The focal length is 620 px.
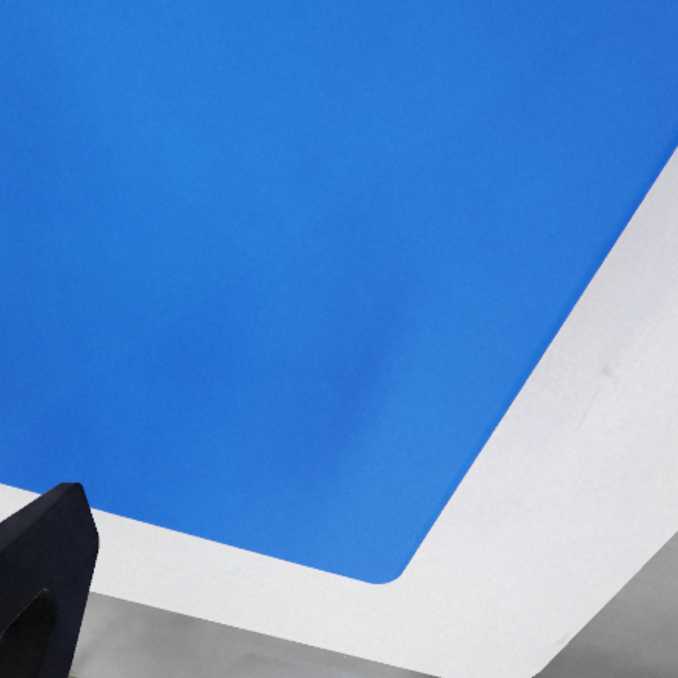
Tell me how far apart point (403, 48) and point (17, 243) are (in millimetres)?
126

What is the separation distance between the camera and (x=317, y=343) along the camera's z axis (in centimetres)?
20.1

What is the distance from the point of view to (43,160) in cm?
17.4

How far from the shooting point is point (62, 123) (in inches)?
6.63

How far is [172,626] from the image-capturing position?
1.737 metres

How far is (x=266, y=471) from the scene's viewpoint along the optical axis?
233mm

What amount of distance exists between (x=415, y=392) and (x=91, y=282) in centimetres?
11.0

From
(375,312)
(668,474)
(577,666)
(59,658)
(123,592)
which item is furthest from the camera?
(577,666)

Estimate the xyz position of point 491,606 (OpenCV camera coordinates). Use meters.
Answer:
(0.100, 0.175, 0.398)

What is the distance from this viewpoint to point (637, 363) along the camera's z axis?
11.44 inches

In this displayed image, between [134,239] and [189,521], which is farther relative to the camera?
[189,521]

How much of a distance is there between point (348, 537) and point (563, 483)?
0.147 m

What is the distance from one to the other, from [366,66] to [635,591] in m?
1.711

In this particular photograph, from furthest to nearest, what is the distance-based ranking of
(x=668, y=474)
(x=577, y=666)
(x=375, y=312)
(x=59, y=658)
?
(x=577, y=666), (x=668, y=474), (x=375, y=312), (x=59, y=658)

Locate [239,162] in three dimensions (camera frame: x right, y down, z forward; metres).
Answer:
(-0.027, -0.048, 0.171)

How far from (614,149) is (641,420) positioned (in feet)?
0.626

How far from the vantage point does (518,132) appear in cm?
16.1

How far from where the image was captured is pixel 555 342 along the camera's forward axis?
28.7 centimetres

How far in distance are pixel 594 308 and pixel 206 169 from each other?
0.187 m

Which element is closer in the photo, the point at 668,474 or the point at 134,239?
the point at 134,239

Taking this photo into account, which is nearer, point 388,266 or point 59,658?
point 59,658

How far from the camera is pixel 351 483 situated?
0.234 meters

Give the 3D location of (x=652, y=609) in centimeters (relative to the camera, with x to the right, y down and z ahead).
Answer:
(81.0, 69.9, 156.3)
